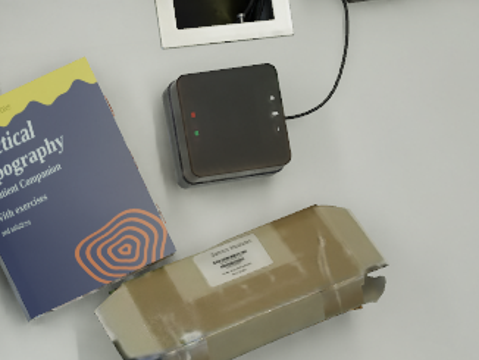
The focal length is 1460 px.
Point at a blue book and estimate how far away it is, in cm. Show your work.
Pixel: (46, 147)
Edge pixels: (10, 91), (103, 287)
Size in pixels = √((103 − 10)² + (287 − 91)²) = 217 px
Actual size ≈ 24.0 cm
Depth = focal length × actual size ÷ size in pixels = 1460 × 24.0 ÷ 217 = 161.5 cm
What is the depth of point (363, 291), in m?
1.593
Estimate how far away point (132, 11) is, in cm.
168.7
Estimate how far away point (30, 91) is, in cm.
161.7
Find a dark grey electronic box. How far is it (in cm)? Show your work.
Pixel: (209, 119)
Edge pixels: (169, 135), (284, 116)
Size in pixels = √((284 − 169)² + (135 − 116)²) = 117 px
Actual size ≈ 13.2 cm
Depth = focal length × actual size ÷ size in pixels = 1460 × 13.2 ÷ 117 = 164.7 cm
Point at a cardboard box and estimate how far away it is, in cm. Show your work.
Pixel: (319, 276)
Edge pixels: (114, 347), (374, 241)
Size in pixels = √((374 − 114)² + (347 − 241)²) = 281 px
Actual size ≈ 31.5 cm
Depth = focal length × actual size ÷ size in pixels = 1460 × 31.5 ÷ 281 = 163.7 cm
